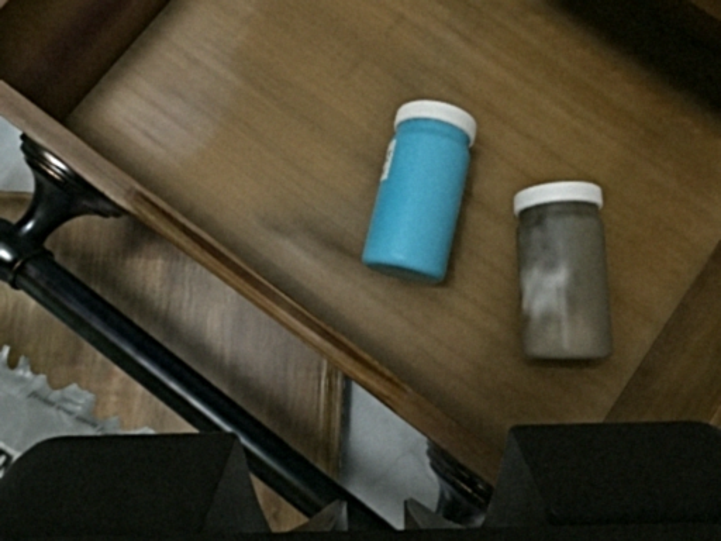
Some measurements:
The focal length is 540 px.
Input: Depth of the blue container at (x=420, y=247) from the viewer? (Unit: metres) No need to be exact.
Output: Approximately 0.25 metres.
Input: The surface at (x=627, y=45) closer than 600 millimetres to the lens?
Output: Yes.
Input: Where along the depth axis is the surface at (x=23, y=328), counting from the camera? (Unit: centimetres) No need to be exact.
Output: The surface at (x=23, y=328) sits about 31 centimetres away.
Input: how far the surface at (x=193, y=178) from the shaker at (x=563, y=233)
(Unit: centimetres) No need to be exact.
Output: Estimated: 20 centimetres.
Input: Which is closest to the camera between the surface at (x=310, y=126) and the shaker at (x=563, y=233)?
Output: The shaker at (x=563, y=233) is closest.
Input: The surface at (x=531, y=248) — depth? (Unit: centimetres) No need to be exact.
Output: Around 26 centimetres.
